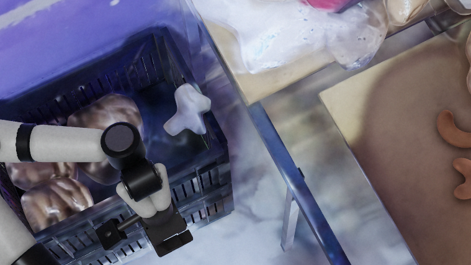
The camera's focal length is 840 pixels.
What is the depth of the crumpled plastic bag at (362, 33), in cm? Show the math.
Physical span ≈ 13.4 cm
Edges: (326, 47), (389, 24)
Apparent span = √((389 - 326)² + (47 - 24)²) = 67 px
Depth = focal length × physical span / apparent span = 840 × 13.4 / 67 = 168.0 cm
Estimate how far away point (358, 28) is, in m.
1.698
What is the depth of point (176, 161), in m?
2.228
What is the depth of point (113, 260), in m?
2.417
